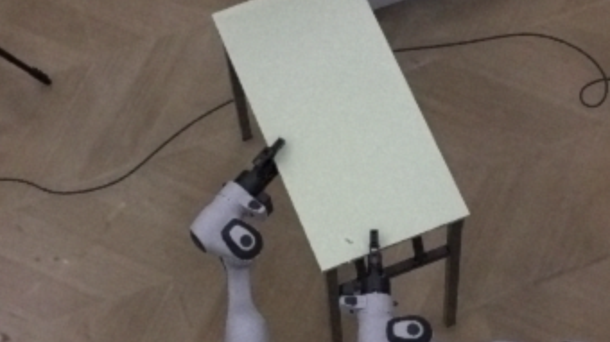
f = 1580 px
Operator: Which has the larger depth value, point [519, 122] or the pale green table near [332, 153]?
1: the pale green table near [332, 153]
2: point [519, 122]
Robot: 2
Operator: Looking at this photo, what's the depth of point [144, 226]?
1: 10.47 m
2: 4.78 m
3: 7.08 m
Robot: 2
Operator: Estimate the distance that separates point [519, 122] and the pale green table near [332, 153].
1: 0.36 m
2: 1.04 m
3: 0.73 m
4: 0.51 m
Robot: 2
